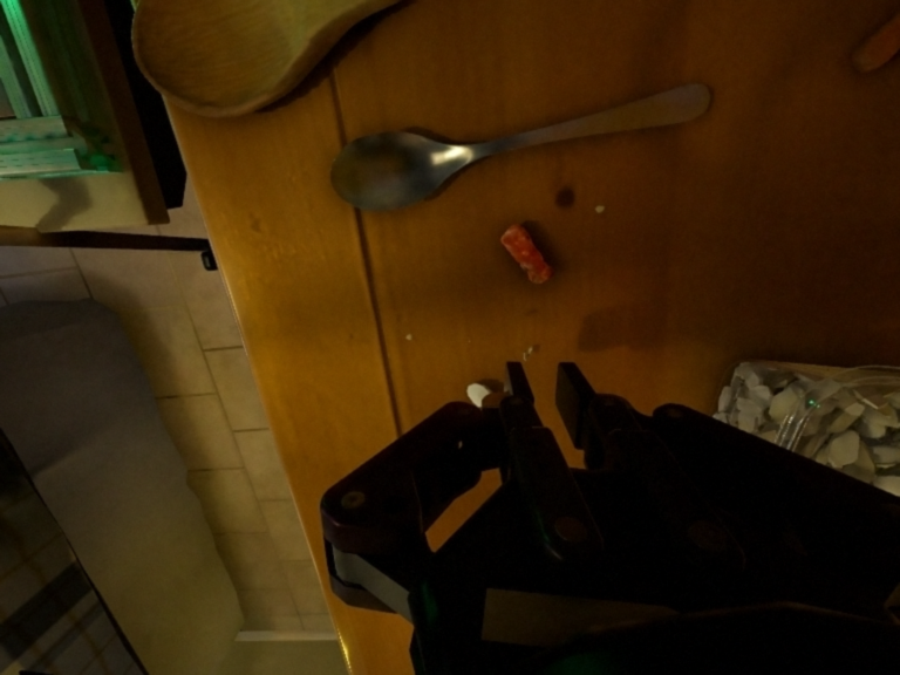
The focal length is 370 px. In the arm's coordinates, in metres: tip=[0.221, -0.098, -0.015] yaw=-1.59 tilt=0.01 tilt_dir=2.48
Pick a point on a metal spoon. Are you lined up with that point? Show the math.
Metal spoon: at (404, 172)
Going straight down, the gripper lands at: (526, 350)
Gap right in the image ≈ -0.063 m
Gap up in the image ≈ 0.092 m
Image right, in the arm's axes = (cos(yaw), sin(yaw)) = (cos(-1.59), sin(-1.59)) = (-0.019, -1.000)
Image up, in the arm's axes = (-sin(yaw), cos(yaw)) = (1.000, -0.019)
Move = gap right × image right + gap up × image up = -0.063 × (-0.019, -1.000) + 0.092 × (1.000, -0.019) = (0.093, 0.061) m
New position = tip + move = (0.221, -0.098) + (0.093, 0.061) = (0.314, -0.037) m
Distance to move = √(0.093² + 0.061²) = 0.111 m
Lined up (within 0.02 m)? 0.111 ≥ 0.02, so no
